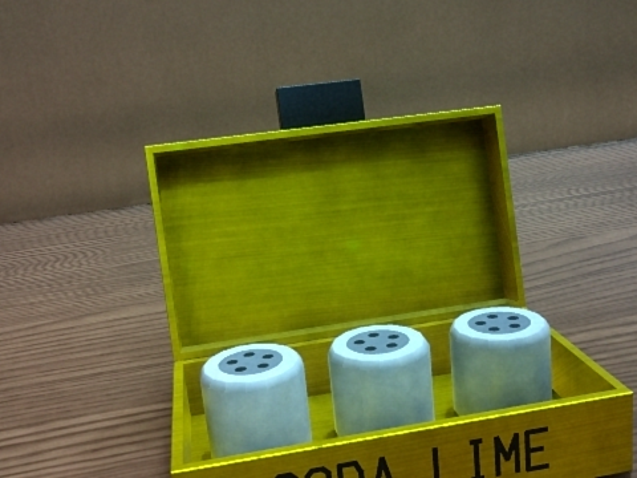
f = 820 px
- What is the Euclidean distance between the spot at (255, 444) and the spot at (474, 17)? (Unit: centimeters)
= 52.6
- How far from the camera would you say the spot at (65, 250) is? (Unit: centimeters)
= 53.9
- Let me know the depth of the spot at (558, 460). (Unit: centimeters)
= 22.1
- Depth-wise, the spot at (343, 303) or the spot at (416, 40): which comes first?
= spot at (343, 303)
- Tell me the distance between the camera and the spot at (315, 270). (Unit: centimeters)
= 29.4
